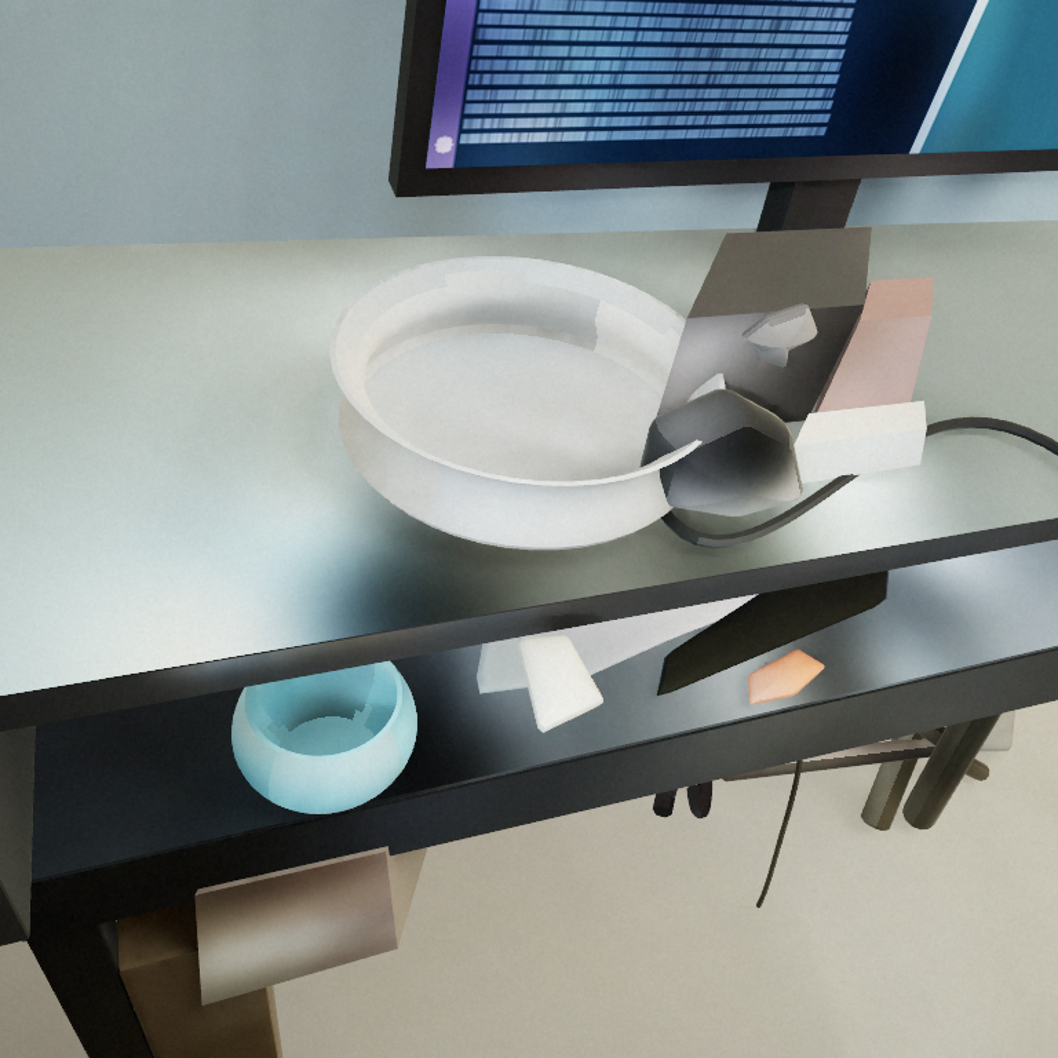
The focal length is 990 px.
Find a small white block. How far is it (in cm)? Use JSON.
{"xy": [566, 692], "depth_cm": 43.2}
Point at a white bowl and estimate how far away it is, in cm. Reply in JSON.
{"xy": [529, 364], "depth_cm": 62.8}
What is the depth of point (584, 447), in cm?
58.1
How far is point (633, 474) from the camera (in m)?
0.47
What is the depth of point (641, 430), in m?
0.60
